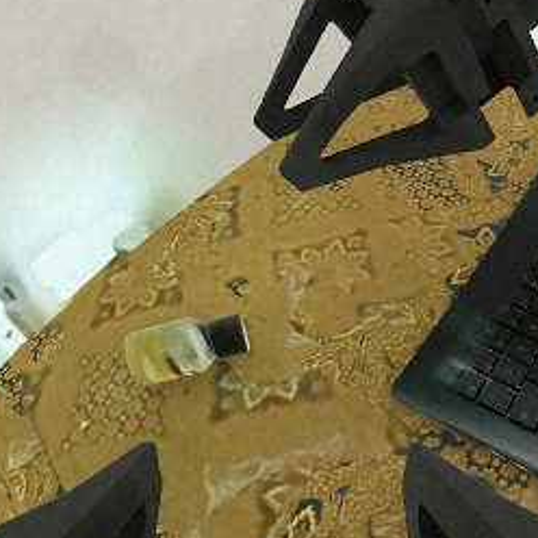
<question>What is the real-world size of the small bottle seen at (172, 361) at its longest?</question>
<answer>roughly 48 mm</answer>
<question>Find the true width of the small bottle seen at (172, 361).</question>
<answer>roughly 30 mm</answer>
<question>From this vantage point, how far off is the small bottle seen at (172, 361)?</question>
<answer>roughly 271 mm</answer>
